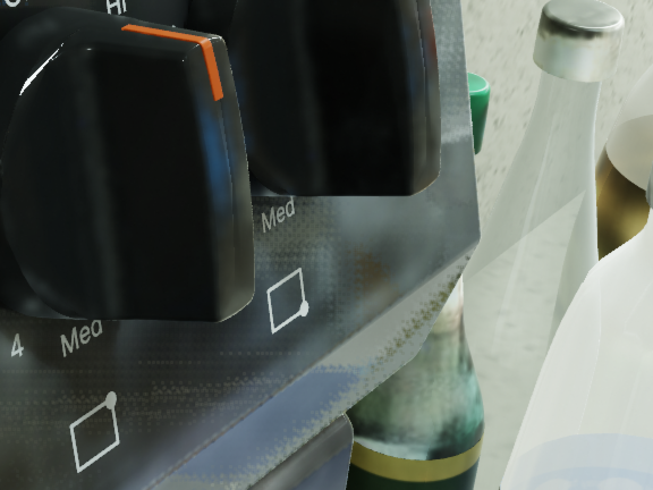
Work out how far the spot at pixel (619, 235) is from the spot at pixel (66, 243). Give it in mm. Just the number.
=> 356
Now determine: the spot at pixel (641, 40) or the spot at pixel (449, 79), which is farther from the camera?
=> spot at pixel (641, 40)
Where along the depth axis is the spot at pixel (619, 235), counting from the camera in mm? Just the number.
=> 710
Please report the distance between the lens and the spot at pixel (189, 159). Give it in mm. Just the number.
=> 370
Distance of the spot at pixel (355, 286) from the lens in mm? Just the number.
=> 484
